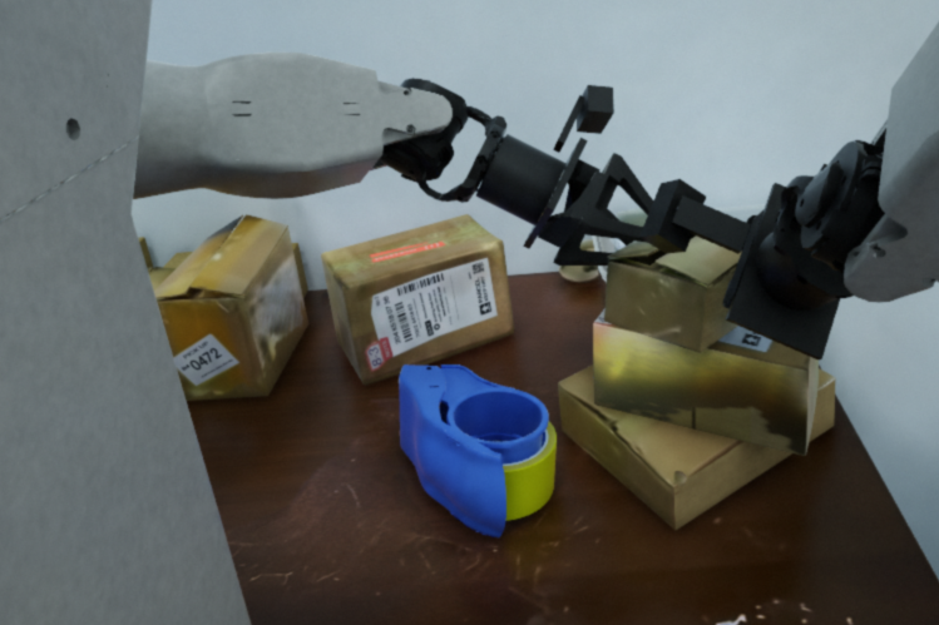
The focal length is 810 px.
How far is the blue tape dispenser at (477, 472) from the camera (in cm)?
67.5
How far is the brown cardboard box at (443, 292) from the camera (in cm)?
85.5
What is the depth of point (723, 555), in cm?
58.8
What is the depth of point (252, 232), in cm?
87.8
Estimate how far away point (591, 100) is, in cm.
67.4
